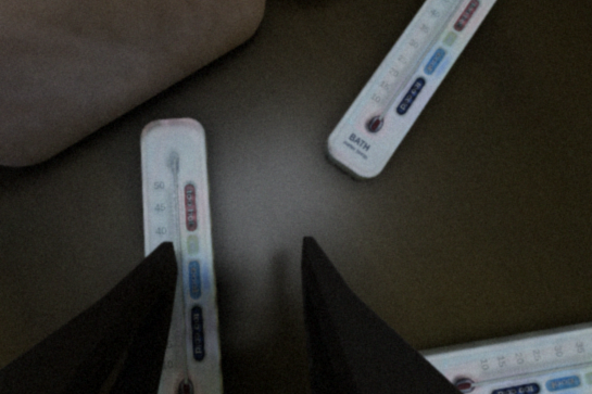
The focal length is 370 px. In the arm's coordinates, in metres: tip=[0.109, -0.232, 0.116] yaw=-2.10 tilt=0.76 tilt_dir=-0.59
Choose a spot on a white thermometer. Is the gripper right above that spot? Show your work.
White thermometer: at (365, 144)
Where the gripper would land: (240, 246)
Error right in the image ~ 0.059 m
Error up in the image ~ 0.048 m
Image right, in the arm's axes = (cos(yaw), sin(yaw)) = (cos(-2.10), sin(-2.10)) = (-0.505, -0.863)
Image up, in the arm's axes = (-sin(yaw), cos(yaw)) = (0.863, -0.505)
Move = error right * image right + error up * image up = 0.059 * (-0.505, -0.863) + 0.048 * (0.863, -0.505) = (0.012, -0.075) m
New position = tip + move = (0.109, -0.232) + (0.012, -0.075) = (0.121, -0.307) m
Length of the move = sqrt(0.012**2 + (-0.075)**2) = 0.076 m
Lined up (within 0.02 m)? 0.076 >= 0.02, so no
